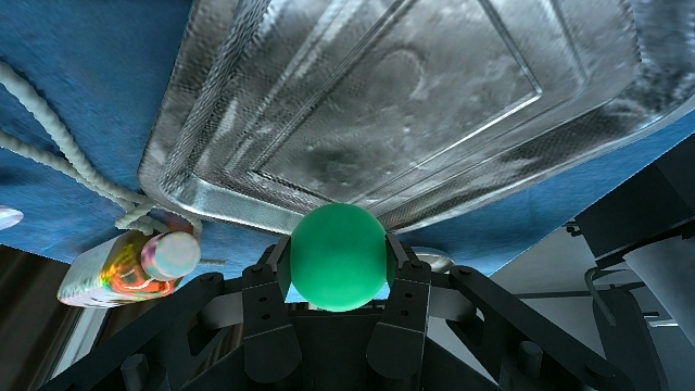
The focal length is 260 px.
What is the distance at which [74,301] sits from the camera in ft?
0.855

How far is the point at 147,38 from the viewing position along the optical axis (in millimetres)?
103

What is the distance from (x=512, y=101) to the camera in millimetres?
131

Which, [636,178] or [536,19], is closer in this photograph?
[536,19]

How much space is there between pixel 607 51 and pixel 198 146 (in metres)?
0.204

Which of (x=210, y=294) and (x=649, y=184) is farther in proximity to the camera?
(x=649, y=184)

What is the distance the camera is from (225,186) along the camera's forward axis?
0.190 m

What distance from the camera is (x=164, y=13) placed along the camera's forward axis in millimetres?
95

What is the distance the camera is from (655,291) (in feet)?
1.038

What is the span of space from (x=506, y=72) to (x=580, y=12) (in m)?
0.028

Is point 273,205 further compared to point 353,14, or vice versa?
point 273,205

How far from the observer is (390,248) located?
0.132 m

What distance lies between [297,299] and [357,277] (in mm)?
520

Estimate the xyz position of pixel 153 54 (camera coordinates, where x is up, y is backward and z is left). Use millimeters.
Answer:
(58, -108, 80)

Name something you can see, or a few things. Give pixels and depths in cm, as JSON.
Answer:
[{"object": "braided cord", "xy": [25, 93], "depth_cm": 11.5}, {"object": "drink bottle", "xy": [122, 284], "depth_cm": 21.6}, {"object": "green ball", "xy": [351, 264], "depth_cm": 12.9}]

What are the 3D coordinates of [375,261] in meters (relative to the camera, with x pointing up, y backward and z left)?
(-0.034, -0.135, -0.014)

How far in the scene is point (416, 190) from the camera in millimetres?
201

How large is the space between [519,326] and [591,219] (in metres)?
0.431
